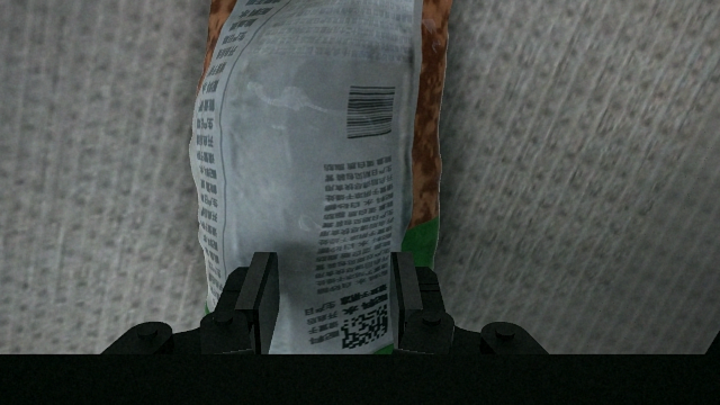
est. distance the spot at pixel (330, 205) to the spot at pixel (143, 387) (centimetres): 17.5
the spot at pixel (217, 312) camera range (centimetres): 17.6
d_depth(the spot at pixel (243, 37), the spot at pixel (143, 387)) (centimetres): 16.6
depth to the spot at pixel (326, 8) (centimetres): 20.7
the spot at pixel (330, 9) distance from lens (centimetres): 20.7
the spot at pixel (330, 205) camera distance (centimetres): 22.2
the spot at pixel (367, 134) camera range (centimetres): 21.3
